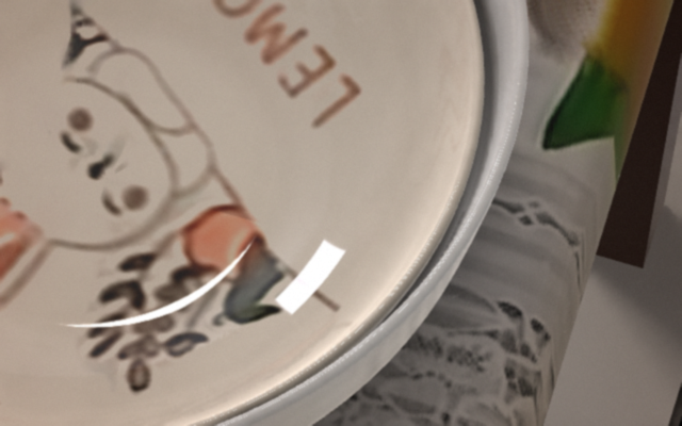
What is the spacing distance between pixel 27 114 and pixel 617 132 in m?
0.149

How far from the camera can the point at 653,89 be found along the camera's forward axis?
1135 millimetres

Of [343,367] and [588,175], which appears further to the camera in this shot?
[588,175]

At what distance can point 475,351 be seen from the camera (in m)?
0.488

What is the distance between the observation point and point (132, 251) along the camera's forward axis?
0.488 m

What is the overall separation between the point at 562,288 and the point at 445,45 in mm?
72

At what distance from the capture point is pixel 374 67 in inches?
19.41

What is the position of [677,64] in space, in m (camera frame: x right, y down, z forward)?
(0.179, -0.079, 1.106)

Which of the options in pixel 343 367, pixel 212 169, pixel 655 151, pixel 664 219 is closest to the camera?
pixel 343 367

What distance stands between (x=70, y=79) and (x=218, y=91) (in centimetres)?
3.7

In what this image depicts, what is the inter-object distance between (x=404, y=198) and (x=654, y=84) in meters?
0.682

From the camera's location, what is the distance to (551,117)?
1.696 feet

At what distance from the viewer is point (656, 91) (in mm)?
1135

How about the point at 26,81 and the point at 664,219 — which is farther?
the point at 664,219

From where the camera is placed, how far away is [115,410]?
45.6 centimetres

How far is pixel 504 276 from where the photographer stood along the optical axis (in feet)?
1.630

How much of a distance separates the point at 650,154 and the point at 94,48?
0.721 meters

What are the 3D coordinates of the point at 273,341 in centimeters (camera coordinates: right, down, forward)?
(-1.5, 2.9, 46.4)

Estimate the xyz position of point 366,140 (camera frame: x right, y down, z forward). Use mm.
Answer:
(6, -17, 488)

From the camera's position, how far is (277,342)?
46.2cm

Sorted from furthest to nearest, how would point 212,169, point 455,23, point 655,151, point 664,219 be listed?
point 664,219, point 655,151, point 212,169, point 455,23

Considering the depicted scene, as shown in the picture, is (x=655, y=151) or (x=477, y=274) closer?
(x=477, y=274)

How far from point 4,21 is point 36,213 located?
5.4 centimetres
